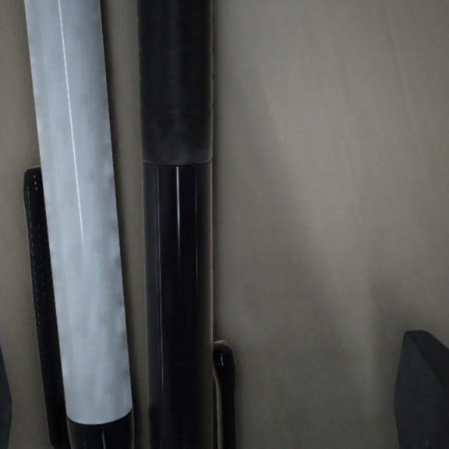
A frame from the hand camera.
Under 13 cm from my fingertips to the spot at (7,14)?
Yes.
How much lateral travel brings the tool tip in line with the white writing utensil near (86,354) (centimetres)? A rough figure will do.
2 cm left.
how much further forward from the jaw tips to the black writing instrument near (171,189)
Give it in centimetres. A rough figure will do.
2 cm.
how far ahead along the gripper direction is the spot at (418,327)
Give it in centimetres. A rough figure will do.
2 cm.
